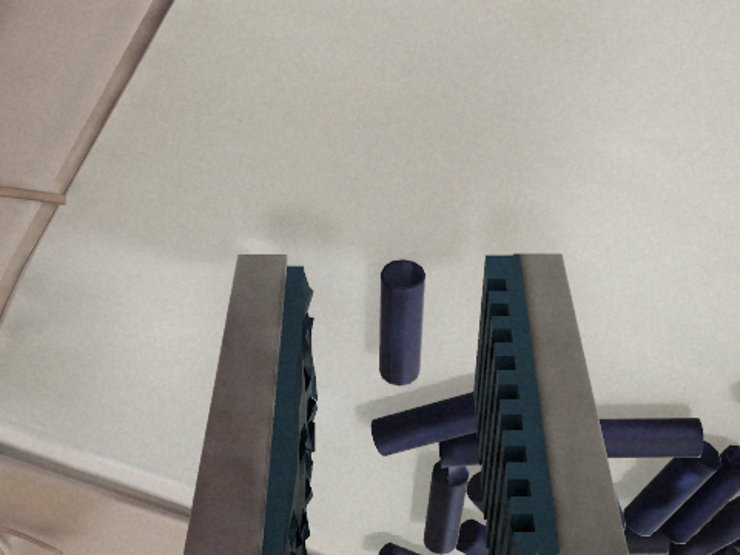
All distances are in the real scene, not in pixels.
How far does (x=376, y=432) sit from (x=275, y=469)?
6.9 cm

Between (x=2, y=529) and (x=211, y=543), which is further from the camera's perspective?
(x=2, y=529)

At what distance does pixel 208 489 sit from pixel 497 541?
0.031m

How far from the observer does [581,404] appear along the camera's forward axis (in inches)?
4.53

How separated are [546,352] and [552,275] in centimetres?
1.2

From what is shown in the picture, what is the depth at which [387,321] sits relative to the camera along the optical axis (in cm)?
16.0

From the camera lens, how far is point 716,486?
18.5 cm

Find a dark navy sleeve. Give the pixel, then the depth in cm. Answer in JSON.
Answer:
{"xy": [398, 304], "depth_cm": 15.7}

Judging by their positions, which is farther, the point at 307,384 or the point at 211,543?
the point at 307,384

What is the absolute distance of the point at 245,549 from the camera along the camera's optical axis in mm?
103

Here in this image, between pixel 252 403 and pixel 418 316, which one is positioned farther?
pixel 418 316

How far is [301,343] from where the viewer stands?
123mm

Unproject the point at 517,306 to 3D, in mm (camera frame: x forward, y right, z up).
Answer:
(125, 16, -3)

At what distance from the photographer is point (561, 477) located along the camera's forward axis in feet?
0.356

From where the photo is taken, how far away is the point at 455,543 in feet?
0.650

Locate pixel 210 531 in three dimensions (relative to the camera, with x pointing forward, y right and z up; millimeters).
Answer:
(104, -15, -23)

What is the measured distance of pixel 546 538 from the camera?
0.339ft
